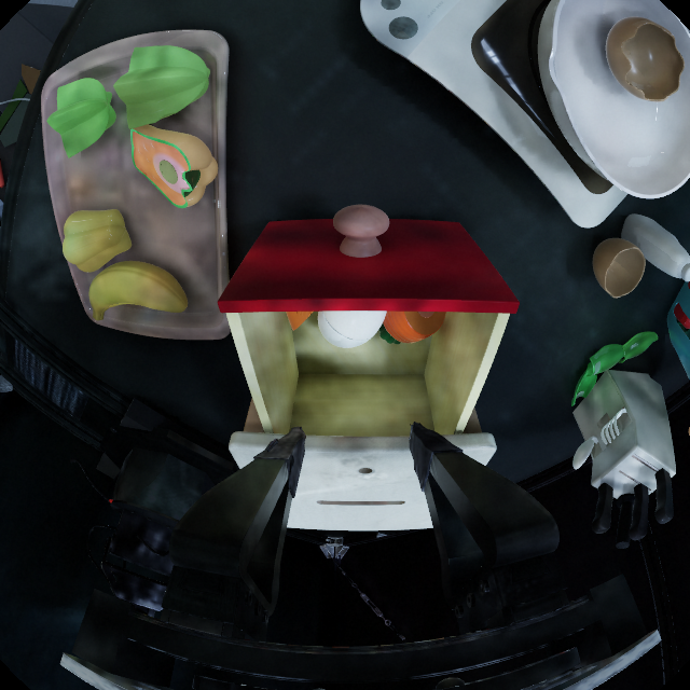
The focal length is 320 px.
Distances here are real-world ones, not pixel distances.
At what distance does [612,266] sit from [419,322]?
0.17 meters

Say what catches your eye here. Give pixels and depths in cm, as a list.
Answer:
- yellow toy pepper (98, 231): 16.5 cm
- light green toy fruit (91, 104): 9.8 cm
- yellow banana (110, 285): 18.1 cm
- black-handled knife (638, 508): 17.6 cm
- small white toy jug (664, 244): 12.9 cm

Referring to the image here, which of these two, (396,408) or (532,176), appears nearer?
(532,176)

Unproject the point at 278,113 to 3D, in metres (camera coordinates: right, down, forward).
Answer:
(-0.037, -0.128, 0.144)

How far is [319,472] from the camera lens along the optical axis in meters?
0.17

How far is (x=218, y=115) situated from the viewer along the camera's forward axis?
0.435ft

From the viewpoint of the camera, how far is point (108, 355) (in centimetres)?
27.2

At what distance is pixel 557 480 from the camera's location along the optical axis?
41.3 centimetres

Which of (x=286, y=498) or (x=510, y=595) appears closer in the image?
(x=510, y=595)

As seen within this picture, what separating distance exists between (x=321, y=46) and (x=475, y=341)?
0.17 meters

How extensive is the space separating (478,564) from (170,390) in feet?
1.04

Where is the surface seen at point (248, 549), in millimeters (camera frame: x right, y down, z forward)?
(-25, 52, 69)

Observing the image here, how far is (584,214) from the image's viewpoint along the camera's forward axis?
14.0 cm

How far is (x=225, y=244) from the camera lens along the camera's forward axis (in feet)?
0.61

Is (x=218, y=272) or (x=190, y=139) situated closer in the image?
(x=190, y=139)

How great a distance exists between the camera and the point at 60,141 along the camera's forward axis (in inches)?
5.15

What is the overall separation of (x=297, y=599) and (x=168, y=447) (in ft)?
1.49

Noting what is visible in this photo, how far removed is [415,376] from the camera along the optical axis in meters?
0.25
